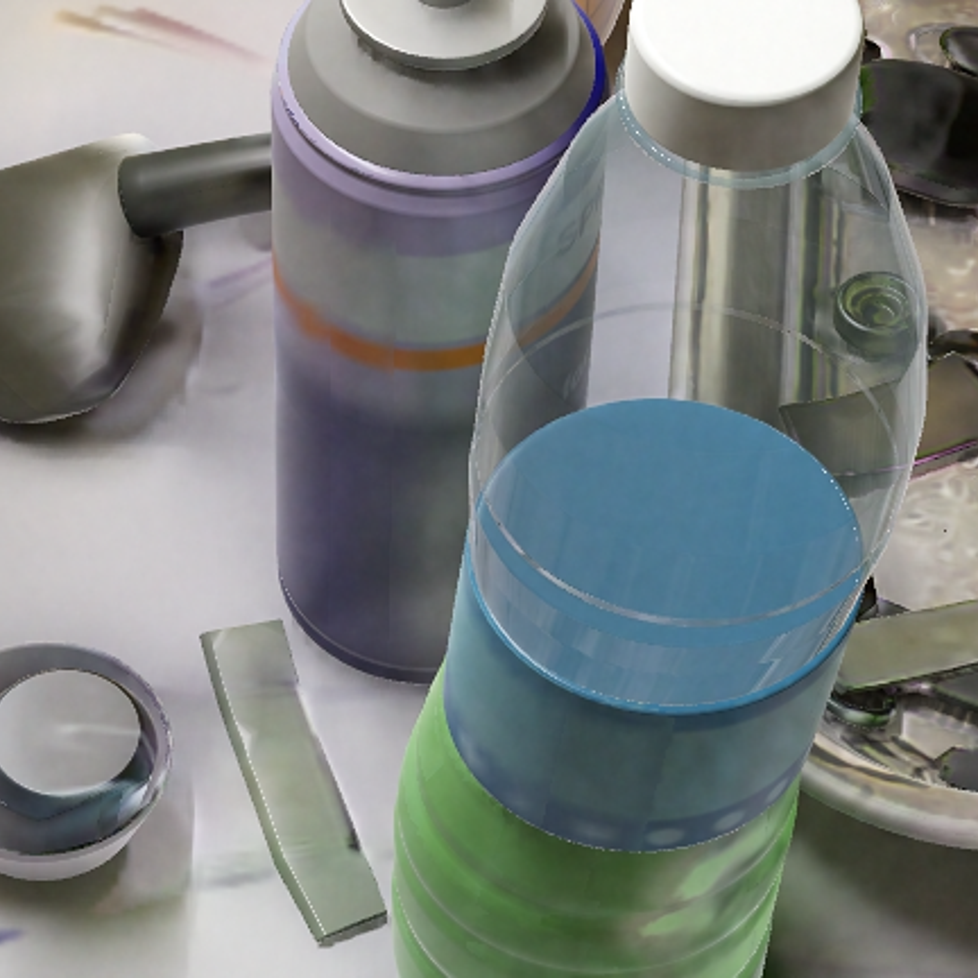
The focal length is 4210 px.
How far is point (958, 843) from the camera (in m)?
0.682
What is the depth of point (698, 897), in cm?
62.8
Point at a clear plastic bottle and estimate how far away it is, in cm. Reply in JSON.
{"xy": [589, 793], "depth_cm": 60.4}
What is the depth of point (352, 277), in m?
0.656
